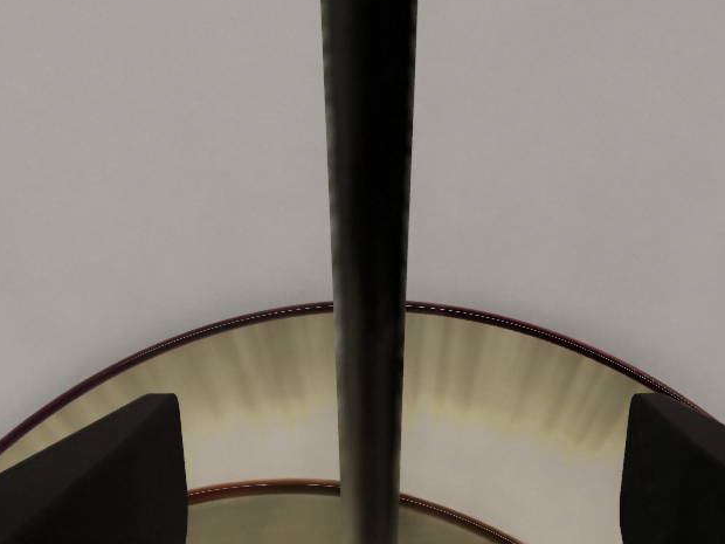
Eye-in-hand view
Give me the in-plane correction for aiming the gripper at the point at x=411, y=136. Measure in centimetres. Reply in plain English.
For the TCP to aim directly at the point at x=411, y=136, the required in-plane correction is 0.1 centimetres to the right and 2.1 centimetres up.
Report the depth value at the point at x=411, y=136. Measure in centimetres. Reply in plain English.
In camera coordinates, the point at x=411, y=136 has a depth of 11.2 centimetres.
In the wrist view, how should the gripper be shifted to sit in line with the point at x=405, y=462? Measure in centimetres. Reply in plain English.
You point straight at the point at x=405, y=462 after moving 0.1 centimetres to the right and 5.8 centimetres down.
Determine if the end effector, advanced 3.4 centimetres along its pointing direction, would still be short of the point at x=405, y=462. Reply YES or NO.
YES
